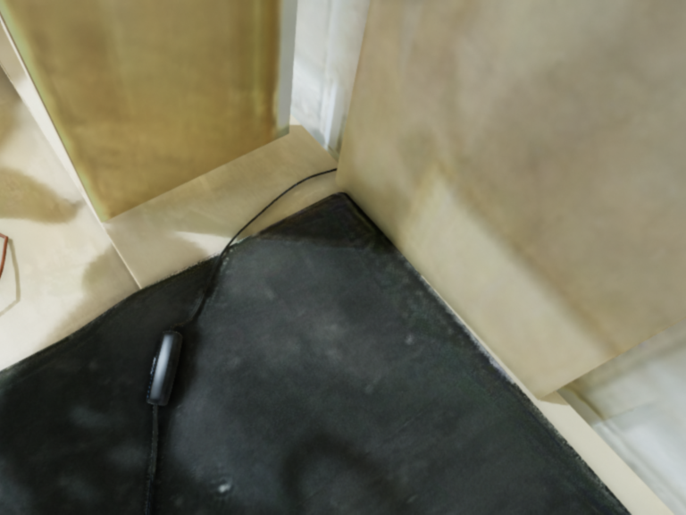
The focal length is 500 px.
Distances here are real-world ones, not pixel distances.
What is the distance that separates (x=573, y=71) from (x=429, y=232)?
0.665ft

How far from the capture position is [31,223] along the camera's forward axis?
495 millimetres

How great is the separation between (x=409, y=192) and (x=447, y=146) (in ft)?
0.246

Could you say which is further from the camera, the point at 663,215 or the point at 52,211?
the point at 52,211

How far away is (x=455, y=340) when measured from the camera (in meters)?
0.477

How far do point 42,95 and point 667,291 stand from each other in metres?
0.438

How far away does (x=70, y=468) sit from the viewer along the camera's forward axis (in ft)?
1.267

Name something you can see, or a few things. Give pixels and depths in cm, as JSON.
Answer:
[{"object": "black inline cable module", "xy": [157, 383], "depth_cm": 40.5}]

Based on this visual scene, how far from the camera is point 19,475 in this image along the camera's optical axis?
37.8 centimetres

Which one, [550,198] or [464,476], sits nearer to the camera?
[550,198]

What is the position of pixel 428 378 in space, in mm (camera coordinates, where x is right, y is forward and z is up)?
(75, 454, -109)

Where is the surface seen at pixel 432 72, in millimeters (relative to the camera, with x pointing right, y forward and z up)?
(64, 366, 134)

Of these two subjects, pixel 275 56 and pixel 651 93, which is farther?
pixel 275 56

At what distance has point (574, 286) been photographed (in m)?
0.362

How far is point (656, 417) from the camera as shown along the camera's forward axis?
435 millimetres

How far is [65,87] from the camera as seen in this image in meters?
0.359

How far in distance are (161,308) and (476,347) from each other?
0.973ft

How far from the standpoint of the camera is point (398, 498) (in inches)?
15.68
